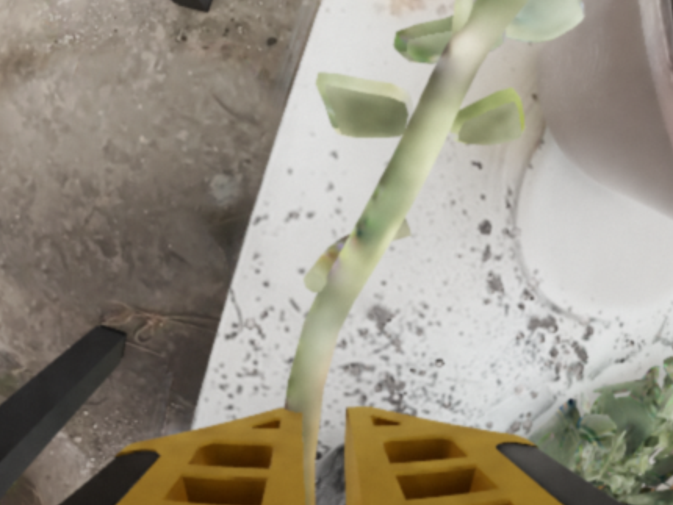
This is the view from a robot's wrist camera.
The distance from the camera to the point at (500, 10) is 0.067 meters.
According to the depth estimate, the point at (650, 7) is 0.087 meters from the camera.
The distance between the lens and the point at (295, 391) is 0.083 meters.
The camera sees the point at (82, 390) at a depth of 0.440 meters.
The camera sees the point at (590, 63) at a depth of 0.133 meters.
